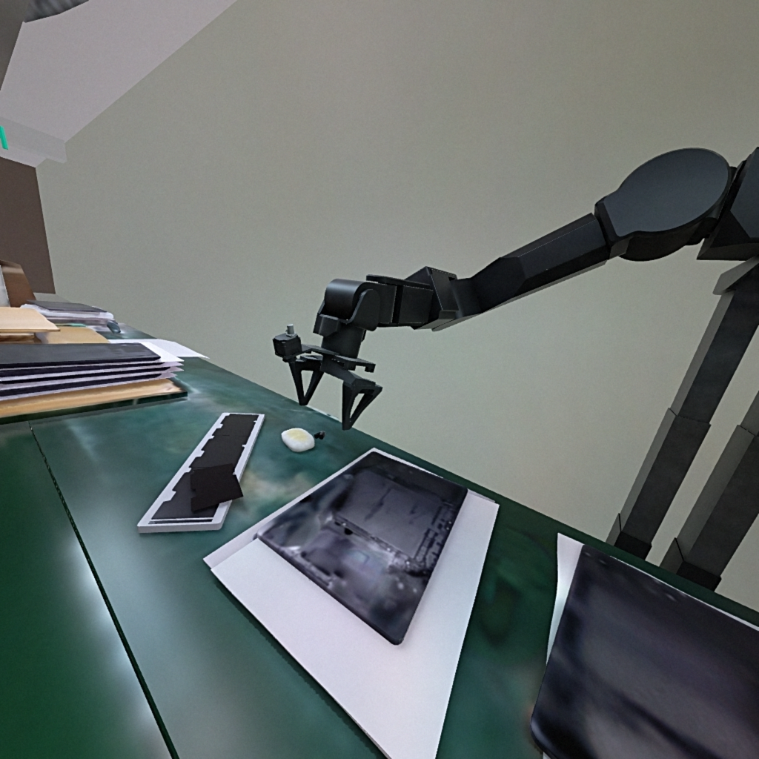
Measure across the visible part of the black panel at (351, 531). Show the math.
Actual span ~ 16.5 cm
Endpoints: (292, 505), (435, 568)
Span in pixels = sqrt((435 - 292)**2 + (568 - 505)**2) = 156 px
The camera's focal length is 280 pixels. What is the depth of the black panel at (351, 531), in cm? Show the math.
Distance from the camera = focal length * actual span / span in pixels = 280 * 16.5 / 156 = 29.6 cm
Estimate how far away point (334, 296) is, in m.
0.386
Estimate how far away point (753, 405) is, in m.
0.493
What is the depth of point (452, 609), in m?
0.234
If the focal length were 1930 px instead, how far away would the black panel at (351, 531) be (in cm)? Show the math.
Distance from the camera = focal length * actual span / span in pixels = 1930 * 16.5 / 156 = 204.1 cm
